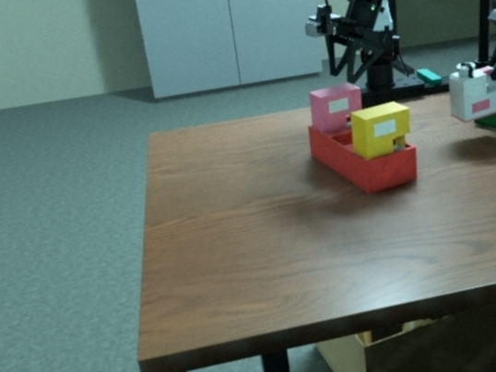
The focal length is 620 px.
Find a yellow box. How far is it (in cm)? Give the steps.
Position in the image: (386, 121)
Opposite edges: (352, 137), (409, 123)
Size in pixels = sqrt((409 - 352)^2 + (137 - 123)^2) = 59 px
Actual size ≈ 9.7 cm
Depth = focal length * actual size / size in pixels = 620 * 9.7 / 59 = 101.9 cm
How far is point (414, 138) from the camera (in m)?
1.234
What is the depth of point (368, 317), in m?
0.745
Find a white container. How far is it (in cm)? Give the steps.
Position in the image: (469, 100)
Opposite edges: (473, 63), (477, 118)
Size in pixels = sqrt((477 - 473)^2 + (118 - 63)^2) = 55 px
Actual size ≈ 10.5 cm
Depth = focal length * actual size / size in pixels = 620 * 10.5 / 55 = 118.4 cm
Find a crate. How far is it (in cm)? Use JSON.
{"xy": [340, 156], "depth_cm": 109.1}
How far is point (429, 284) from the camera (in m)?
0.777
